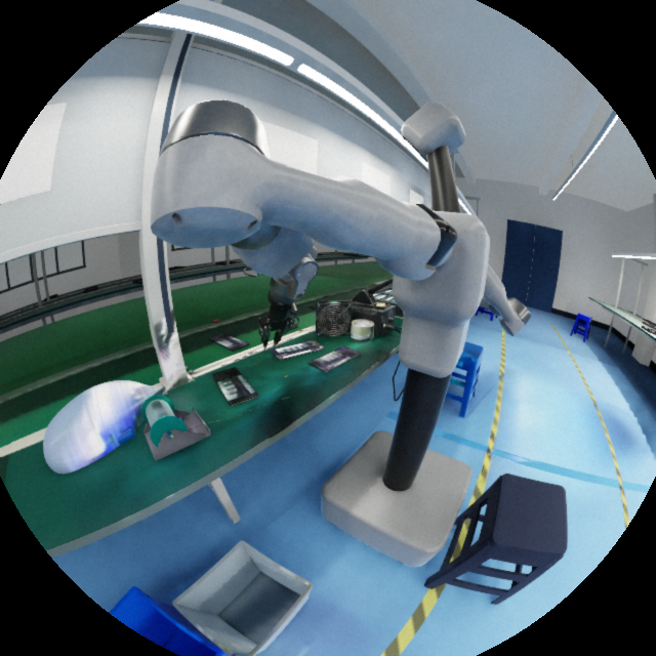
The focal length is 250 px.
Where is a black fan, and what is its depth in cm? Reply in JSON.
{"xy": [338, 321], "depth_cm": 87.9}
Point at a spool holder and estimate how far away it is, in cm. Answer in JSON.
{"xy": [169, 435], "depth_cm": 33.7}
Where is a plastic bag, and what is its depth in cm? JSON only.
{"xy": [100, 434], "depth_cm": 30.1}
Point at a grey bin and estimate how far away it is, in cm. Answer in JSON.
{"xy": [265, 597], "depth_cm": 49.9}
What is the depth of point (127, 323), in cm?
98.0
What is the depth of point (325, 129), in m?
0.723
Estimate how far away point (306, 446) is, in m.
1.329
